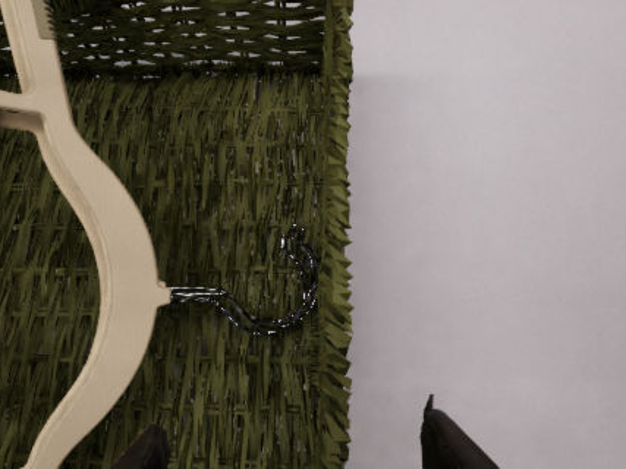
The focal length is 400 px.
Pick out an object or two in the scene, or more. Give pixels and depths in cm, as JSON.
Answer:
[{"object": "beige clothes hanger", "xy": [138, 283], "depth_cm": 16.7}]

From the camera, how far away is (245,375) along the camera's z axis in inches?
8.05

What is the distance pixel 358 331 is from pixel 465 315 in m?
0.060

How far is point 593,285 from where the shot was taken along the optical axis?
0.750 feet

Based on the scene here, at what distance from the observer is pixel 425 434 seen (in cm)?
9.4

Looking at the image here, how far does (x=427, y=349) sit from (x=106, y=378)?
15.7 centimetres

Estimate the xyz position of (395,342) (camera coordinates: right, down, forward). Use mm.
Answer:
(44, 58, 219)

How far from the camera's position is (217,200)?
23.6 centimetres

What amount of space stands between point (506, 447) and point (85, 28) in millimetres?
322

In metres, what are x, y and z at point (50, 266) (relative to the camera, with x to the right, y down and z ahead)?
(-0.149, 0.018, 0.220)

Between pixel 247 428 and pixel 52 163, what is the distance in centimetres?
15.1

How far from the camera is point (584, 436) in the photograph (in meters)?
0.205

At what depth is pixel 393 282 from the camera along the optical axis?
22.9 cm

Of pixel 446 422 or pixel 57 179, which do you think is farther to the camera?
pixel 57 179

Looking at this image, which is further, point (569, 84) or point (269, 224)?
point (569, 84)

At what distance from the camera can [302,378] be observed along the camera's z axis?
0.206 m

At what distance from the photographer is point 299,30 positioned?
0.231m

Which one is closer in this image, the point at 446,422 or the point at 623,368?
the point at 446,422
